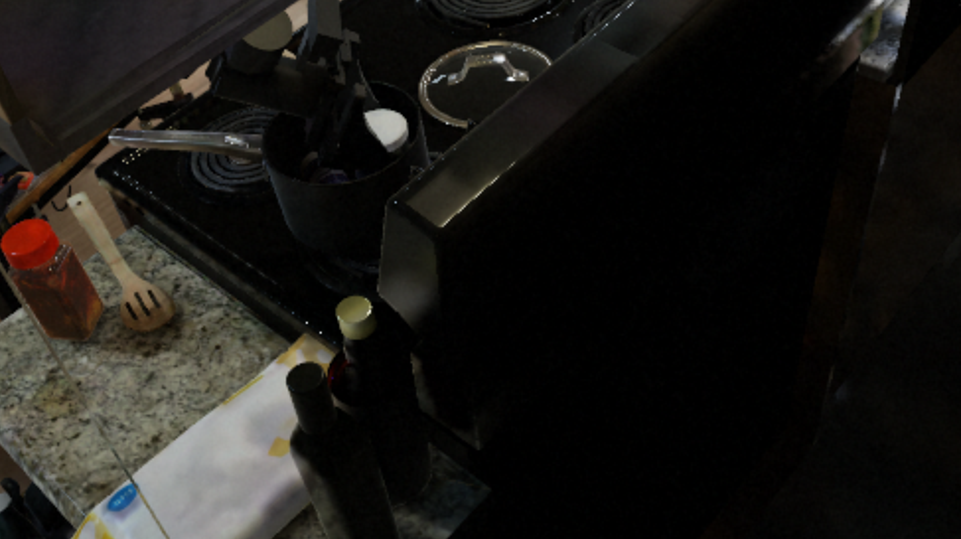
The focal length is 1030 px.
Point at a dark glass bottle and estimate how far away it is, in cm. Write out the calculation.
Position in the image: (364, 508)
Edges: (314, 505), (382, 478)
Apparent size = sqrt((382 - 314)^2 + (505 - 478)^2) = 73 px
Actual size ≈ 6.2 cm
Distance = focal length * actual size / apparent size = 1030 * 6.2 / 73 = 87.5 cm
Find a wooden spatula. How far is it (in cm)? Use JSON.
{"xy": [101, 245], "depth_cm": 128.6}
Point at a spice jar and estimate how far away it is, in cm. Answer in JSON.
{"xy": [64, 314], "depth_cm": 115.1}
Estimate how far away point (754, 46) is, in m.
1.003
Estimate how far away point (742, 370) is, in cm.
151.8
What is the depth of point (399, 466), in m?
0.923
